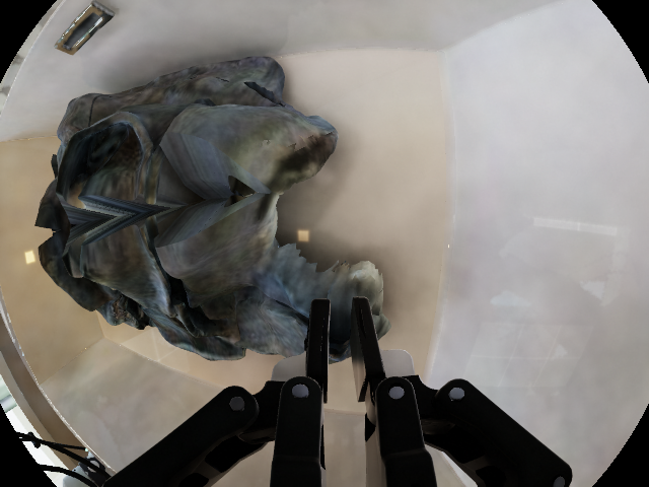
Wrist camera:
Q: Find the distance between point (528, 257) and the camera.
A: roughly 8.8 centimetres
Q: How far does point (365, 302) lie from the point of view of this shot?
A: roughly 9.4 centimetres
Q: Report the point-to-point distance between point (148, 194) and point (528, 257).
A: roughly 17.0 centimetres
